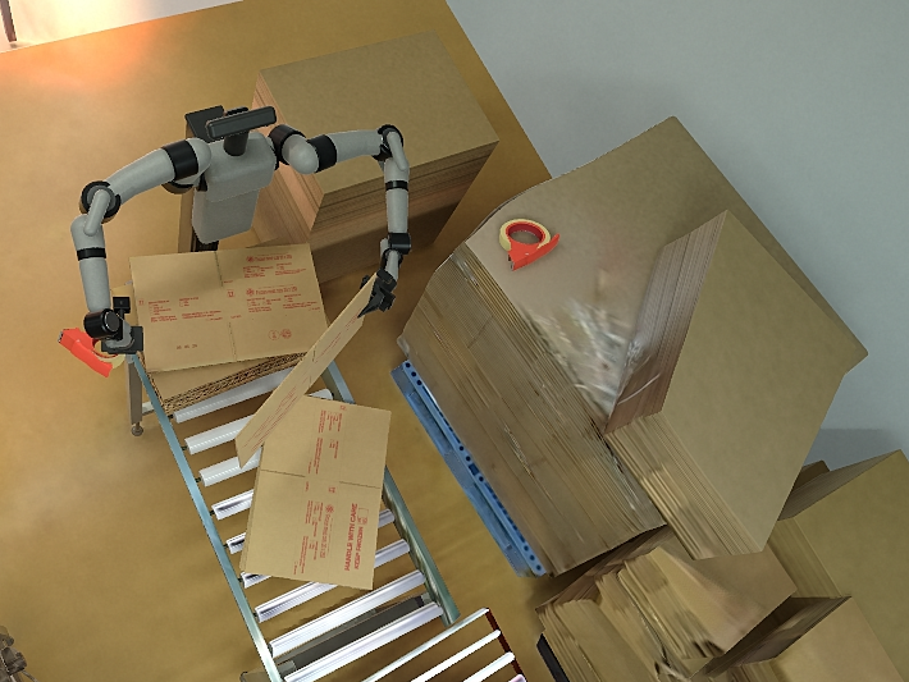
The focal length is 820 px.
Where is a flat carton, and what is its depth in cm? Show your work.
Position in the image: (186, 332)
Endpoints: (137, 316), (319, 291)
Apparent span = sqrt((319 - 137)^2 + (316 - 291)^2) = 184 px
Actual span: about 52.9 cm
Depth = focal length * actual span / apparent span = 820 * 52.9 / 184 = 235.8 cm
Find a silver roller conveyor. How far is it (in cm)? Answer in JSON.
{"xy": [295, 664], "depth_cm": 230.4}
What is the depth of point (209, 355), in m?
2.287
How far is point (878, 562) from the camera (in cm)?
254.3
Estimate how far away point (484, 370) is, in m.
2.820
